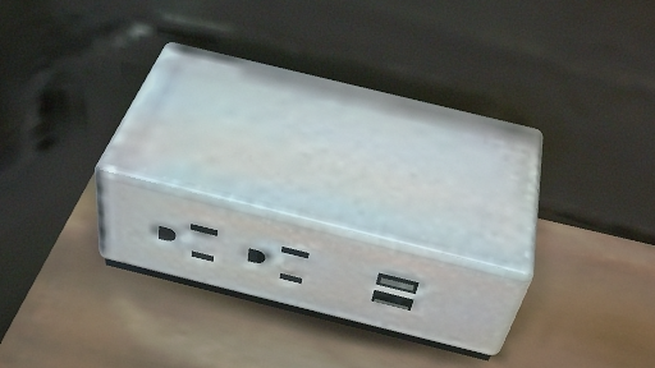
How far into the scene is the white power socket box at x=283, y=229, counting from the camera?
0.296 m

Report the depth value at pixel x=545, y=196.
0.379 m

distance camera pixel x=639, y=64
0.325 m

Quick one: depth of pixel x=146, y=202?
0.300 m

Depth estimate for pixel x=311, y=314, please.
0.325 m

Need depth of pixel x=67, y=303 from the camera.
0.317 m

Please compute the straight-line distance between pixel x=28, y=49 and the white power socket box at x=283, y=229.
0.138 m

